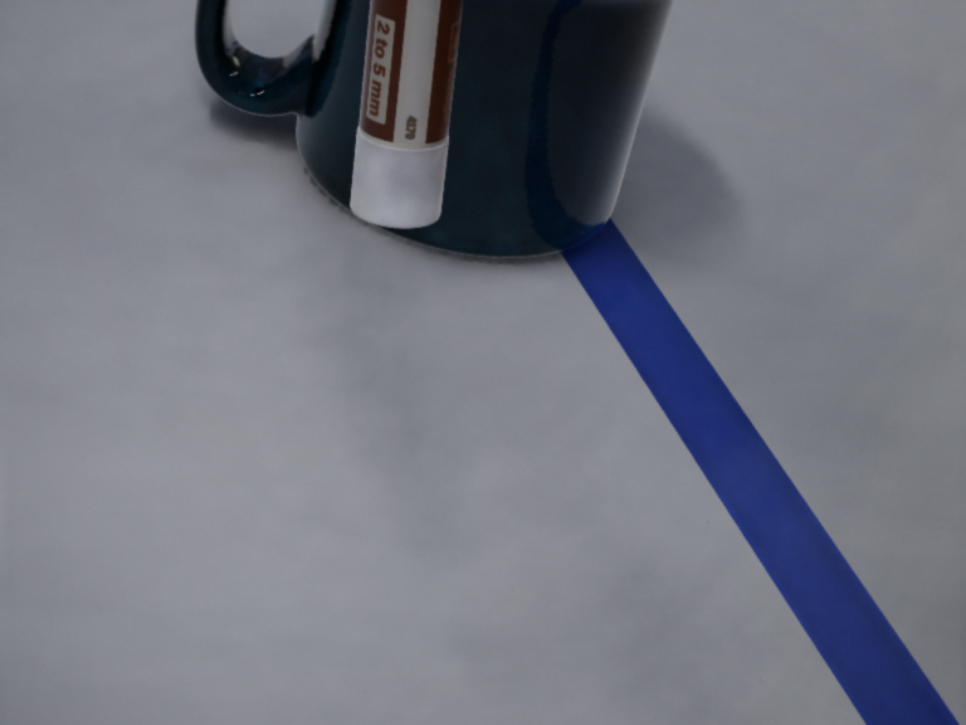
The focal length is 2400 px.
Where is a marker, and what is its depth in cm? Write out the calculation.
Position in the image: (388, 195)
Edge pixels: (361, 107), (450, 116)
Apparent span = √((450 − 361)² + (116 − 107)²) = 89 px
Physical span ≈ 1.7 cm
Distance from the camera = focal length × physical span ÷ apparent span = 2400 × 1.7 ÷ 89 = 45.8 cm
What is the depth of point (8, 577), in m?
0.520
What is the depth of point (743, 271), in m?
0.704
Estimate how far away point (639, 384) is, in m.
0.641
